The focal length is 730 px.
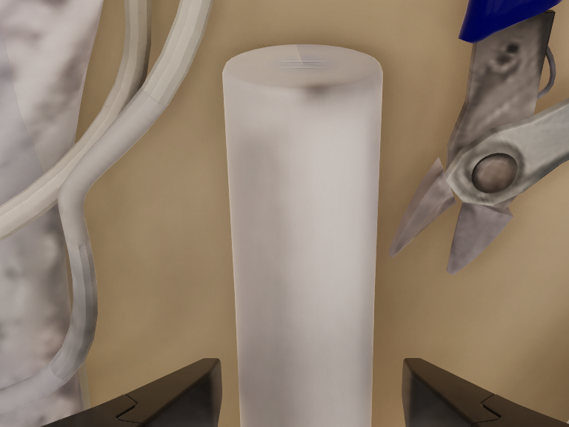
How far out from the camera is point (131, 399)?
0.131 meters

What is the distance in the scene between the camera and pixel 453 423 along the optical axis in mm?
124

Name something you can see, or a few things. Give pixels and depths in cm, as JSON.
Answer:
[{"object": "blue handled pliers", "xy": [517, 150], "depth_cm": 14.7}, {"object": "white cylindrical handle", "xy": [297, 341], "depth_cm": 14.6}, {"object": "white cord", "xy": [124, 124], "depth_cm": 14.0}]

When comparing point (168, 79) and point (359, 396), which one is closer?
point (168, 79)

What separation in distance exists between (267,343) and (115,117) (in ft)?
0.176

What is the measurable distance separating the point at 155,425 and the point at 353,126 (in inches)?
2.37

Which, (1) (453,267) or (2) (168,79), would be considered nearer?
(2) (168,79)

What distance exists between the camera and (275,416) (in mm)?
156

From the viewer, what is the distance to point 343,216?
0.135 metres

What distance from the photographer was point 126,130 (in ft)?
0.460

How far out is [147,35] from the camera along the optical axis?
0.463ft

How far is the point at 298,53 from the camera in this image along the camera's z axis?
141 mm

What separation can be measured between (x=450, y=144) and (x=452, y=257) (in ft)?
0.090

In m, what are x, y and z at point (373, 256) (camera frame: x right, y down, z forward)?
(0.018, 0.009, 0.147)

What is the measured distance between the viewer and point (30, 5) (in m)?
0.137

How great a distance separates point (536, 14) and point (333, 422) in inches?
3.60

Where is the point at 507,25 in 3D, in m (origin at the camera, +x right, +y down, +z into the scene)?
(0.040, -0.034, 0.131)
